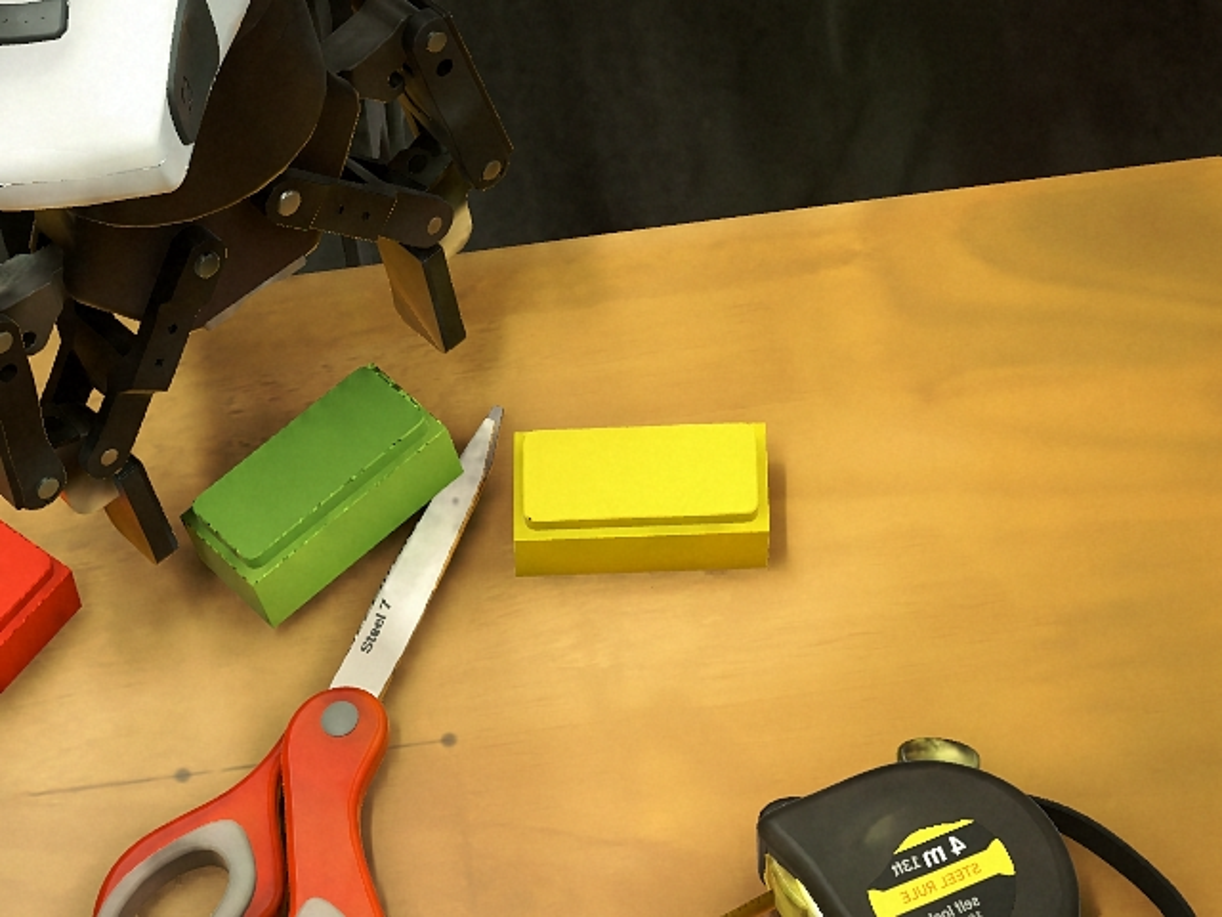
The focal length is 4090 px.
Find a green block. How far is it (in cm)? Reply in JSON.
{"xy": [325, 459], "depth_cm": 101.6}
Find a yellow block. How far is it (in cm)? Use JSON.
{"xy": [571, 493], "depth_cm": 101.3}
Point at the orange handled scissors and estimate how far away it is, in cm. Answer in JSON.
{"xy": [319, 797], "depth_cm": 98.7}
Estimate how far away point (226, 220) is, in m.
0.950
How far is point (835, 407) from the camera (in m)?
1.052
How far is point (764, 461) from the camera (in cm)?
102.1
